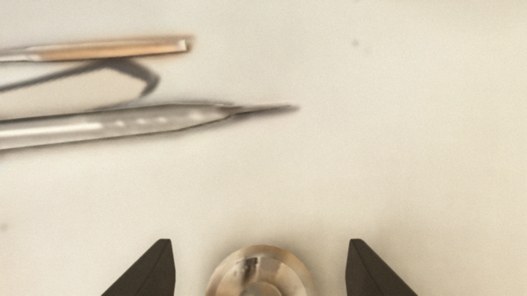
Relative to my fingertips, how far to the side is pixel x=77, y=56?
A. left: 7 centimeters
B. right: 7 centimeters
A
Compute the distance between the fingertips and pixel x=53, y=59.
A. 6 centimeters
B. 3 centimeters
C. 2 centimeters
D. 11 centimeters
D
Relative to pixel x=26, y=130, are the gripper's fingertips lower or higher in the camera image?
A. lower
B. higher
A
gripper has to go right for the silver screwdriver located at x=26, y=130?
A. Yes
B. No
B
